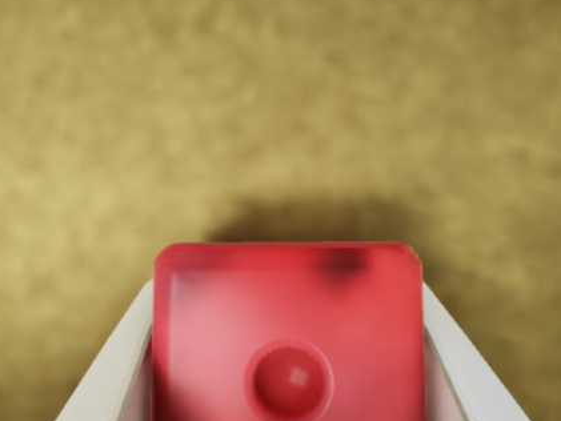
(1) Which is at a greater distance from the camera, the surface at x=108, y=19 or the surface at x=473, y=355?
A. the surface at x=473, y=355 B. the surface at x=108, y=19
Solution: B
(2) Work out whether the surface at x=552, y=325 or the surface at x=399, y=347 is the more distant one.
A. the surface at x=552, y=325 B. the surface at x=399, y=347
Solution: A
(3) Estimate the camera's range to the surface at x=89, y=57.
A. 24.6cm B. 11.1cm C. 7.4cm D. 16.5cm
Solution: B
